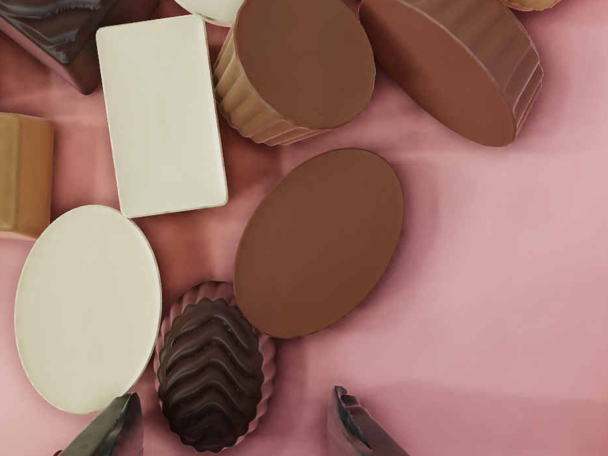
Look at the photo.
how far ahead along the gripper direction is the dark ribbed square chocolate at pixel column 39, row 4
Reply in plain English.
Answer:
In the pointing direction, the distance still to close between the jaws and the dark ribbed square chocolate at pixel column 39, row 4 is 2.0 inches.
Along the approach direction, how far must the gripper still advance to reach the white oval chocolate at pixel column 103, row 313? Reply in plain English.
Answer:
To be level with the white oval chocolate at pixel column 103, row 313, the gripper must still advance 0.4 inches.
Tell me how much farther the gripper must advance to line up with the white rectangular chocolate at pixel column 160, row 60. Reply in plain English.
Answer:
The fingertips would draw even with the white rectangular chocolate at pixel column 160, row 60 after a forward move of 1.7 inches.
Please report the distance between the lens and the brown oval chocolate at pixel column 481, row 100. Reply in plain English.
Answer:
Judging by eye, the brown oval chocolate at pixel column 481, row 100 is 5.3 inches from the camera.
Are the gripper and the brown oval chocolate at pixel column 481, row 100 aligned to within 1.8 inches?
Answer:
no
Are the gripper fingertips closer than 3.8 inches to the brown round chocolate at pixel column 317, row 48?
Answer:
yes
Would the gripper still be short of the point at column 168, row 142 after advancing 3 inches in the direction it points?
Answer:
no
